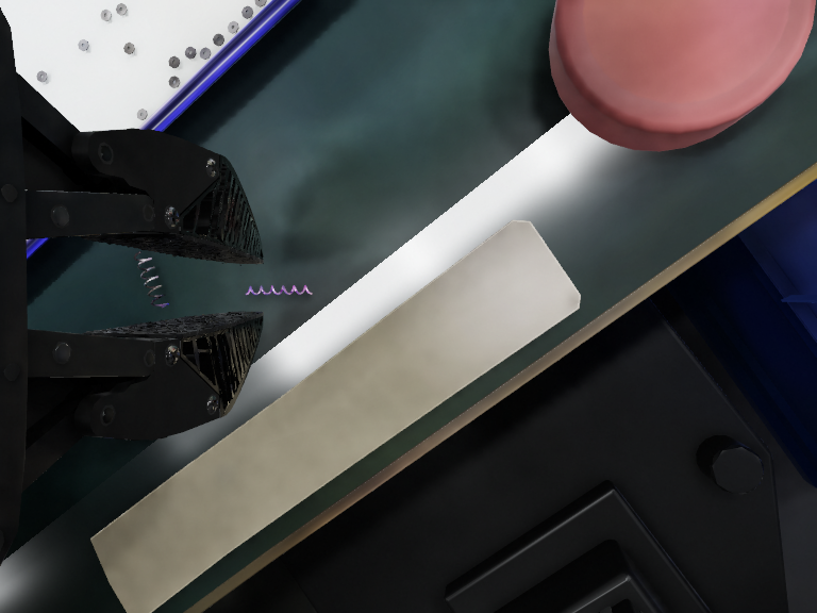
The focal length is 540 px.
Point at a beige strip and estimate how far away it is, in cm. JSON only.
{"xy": [369, 376], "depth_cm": 21.4}
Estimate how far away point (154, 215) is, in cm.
12.3
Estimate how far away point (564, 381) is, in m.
0.65
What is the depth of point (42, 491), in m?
0.25
